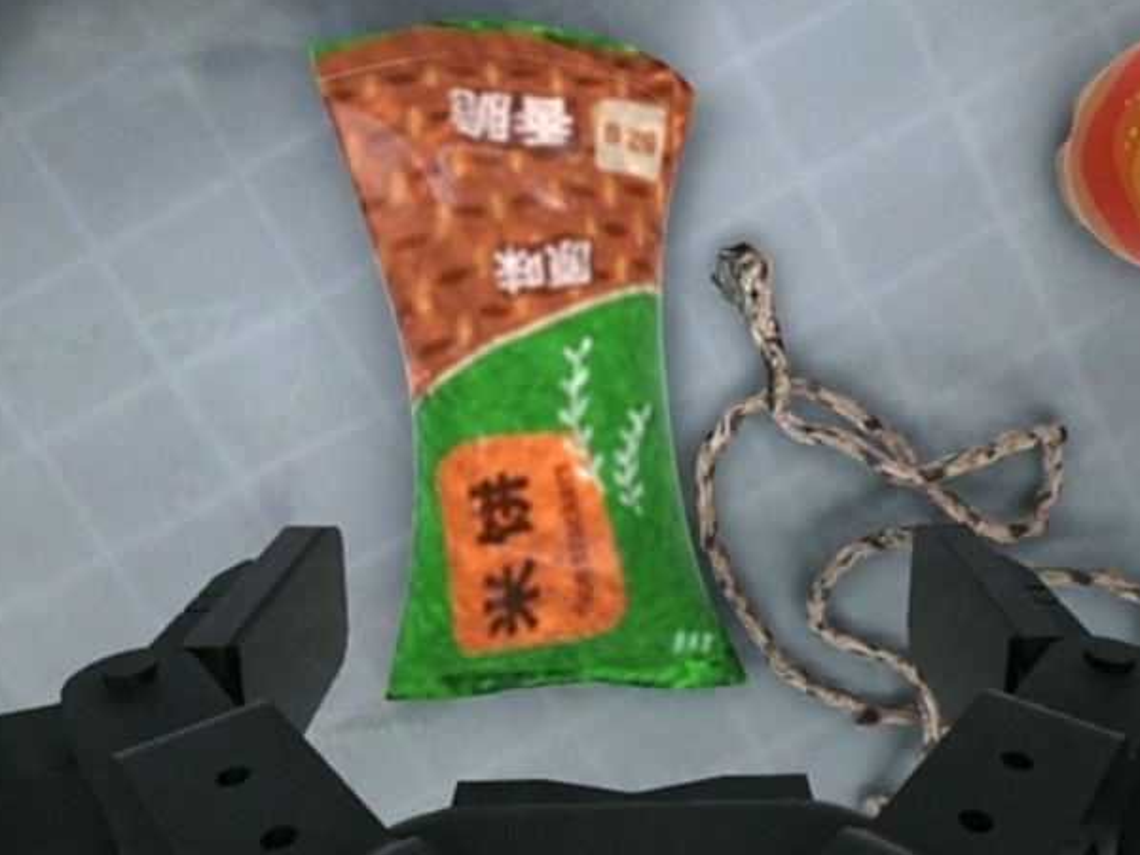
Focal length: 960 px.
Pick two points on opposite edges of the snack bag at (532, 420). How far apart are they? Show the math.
Real span: about 18.6 cm
Endpoints: (497, 21), (556, 684)
Span in the image = sqrt((556 - 497)^2 + (684 - 21)^2) = 666 px
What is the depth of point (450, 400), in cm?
24.9
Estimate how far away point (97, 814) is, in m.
0.09
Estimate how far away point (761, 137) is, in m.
0.28
